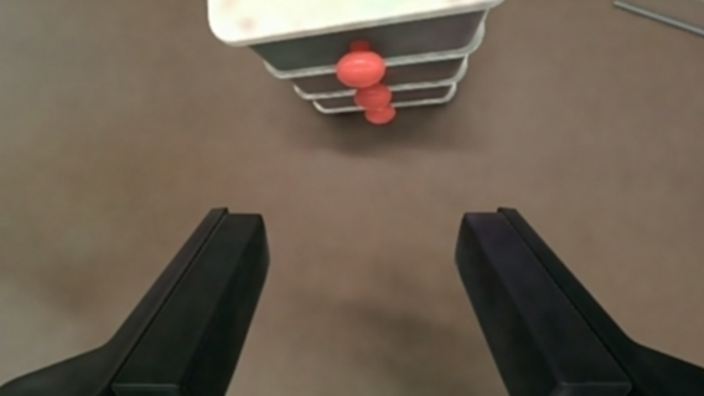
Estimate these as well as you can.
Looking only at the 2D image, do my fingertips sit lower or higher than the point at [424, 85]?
In the 2D image, the fingertips appear lower than the point at [424, 85].
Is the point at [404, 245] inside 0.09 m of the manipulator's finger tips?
No
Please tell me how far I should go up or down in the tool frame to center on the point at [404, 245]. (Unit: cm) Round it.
The up/down offset of the point at [404, 245] from the tool axis, in the tool frame, is 13 cm down.
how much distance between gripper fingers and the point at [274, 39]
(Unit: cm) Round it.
Measured at the fingertips, my distance to the point at [274, 39] is 10 cm.
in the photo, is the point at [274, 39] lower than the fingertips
No.
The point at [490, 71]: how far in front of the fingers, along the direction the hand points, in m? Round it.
Along where the gripper points, the separation between its tips and the point at [490, 71] is 0.20 m.
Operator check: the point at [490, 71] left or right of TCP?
To grasp the point at [490, 71], the jaws have to slide right.
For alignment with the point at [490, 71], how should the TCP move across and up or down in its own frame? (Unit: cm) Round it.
Aligning the claw with the point at [490, 71] in the tool frame takes 12 cm right and 2 cm up.
